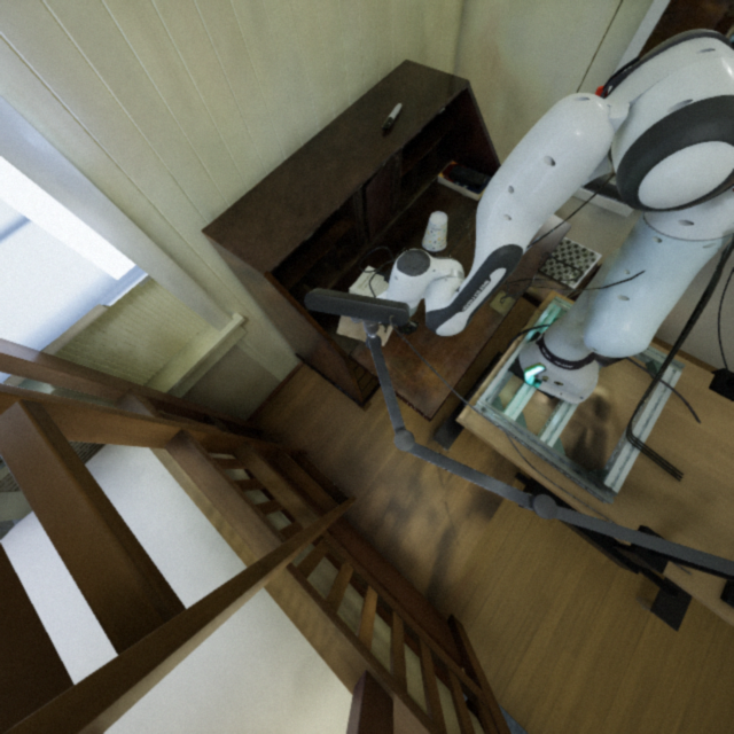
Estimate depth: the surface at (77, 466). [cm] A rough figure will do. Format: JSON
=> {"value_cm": 34}
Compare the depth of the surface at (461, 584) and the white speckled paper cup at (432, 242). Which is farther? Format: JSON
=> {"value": "surface at (461, 584)"}
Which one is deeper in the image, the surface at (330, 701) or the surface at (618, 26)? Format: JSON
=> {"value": "surface at (618, 26)"}
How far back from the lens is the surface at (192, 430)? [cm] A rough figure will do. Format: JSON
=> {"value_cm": 68}
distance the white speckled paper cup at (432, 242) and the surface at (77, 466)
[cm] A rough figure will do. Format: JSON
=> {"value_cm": 105}
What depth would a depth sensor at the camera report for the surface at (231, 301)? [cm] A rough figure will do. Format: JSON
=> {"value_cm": 108}
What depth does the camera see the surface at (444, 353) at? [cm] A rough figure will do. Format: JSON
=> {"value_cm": 93}
